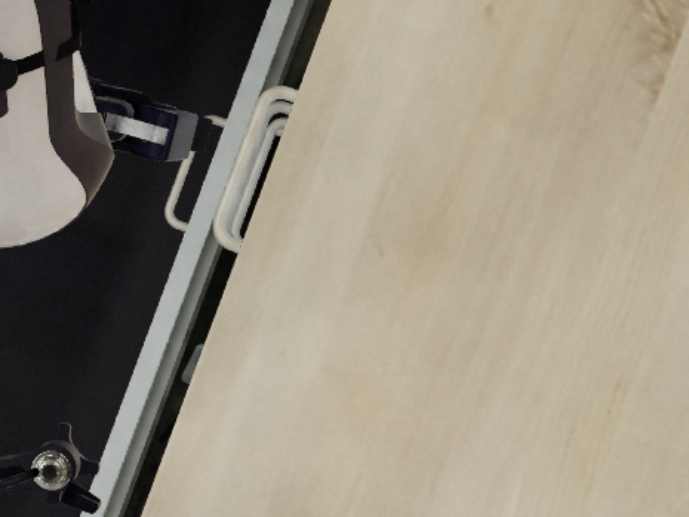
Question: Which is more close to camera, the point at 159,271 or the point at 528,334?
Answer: The point at 528,334.

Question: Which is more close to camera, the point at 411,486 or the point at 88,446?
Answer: The point at 411,486.

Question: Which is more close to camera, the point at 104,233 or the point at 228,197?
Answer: The point at 228,197.

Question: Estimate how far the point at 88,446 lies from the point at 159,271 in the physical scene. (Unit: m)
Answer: 0.19 m.

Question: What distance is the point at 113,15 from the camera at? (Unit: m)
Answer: 2.04 m.

